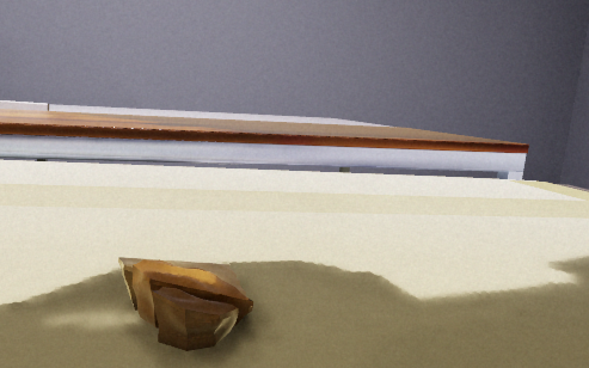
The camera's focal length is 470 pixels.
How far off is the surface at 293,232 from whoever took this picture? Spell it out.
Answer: One hundred seventy-one millimetres.
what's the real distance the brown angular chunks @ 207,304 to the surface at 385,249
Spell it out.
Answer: Eighty-five millimetres.
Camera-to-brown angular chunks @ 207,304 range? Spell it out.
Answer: Eighty-seven millimetres.
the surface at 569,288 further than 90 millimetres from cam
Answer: Yes.
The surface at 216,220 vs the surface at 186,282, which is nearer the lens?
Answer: The surface at 186,282.
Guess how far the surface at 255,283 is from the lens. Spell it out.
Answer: One hundred nineteen millimetres.
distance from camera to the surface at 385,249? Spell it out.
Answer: One hundred fifty-nine millimetres.
